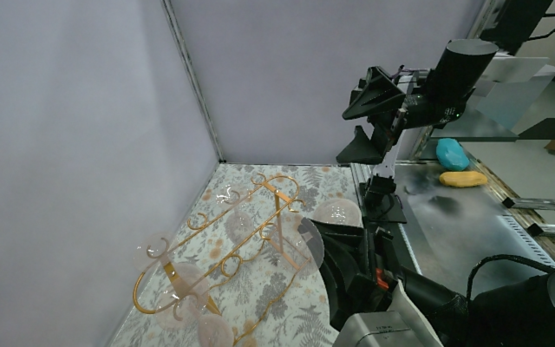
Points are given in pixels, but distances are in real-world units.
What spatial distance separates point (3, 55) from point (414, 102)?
709 millimetres

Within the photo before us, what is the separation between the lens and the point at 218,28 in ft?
2.314

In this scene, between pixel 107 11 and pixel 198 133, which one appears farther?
pixel 198 133

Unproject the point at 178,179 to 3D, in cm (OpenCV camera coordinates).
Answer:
(-41.3, 2.3, 77.8)

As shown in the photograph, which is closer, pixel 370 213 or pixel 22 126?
pixel 22 126

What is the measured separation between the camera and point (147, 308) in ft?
1.810

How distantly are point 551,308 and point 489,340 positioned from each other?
5.0cm

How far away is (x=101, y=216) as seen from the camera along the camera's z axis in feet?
1.616

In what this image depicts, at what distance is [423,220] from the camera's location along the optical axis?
68.8 cm

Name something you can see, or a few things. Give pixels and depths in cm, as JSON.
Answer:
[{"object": "gold metal rack", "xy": [277, 193], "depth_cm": 40.0}, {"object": "translucent pink wine glass", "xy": [287, 231], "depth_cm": 22.0}]

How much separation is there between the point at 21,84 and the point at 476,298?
0.716 m

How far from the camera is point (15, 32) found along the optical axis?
340mm

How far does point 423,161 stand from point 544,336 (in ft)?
3.370

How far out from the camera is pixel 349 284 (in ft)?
0.504

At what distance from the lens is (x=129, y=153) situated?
564 mm

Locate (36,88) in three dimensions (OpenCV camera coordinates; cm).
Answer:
(-47.4, -16.8, 36.9)

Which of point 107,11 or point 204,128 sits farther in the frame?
point 204,128

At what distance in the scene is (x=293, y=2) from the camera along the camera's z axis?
626 mm
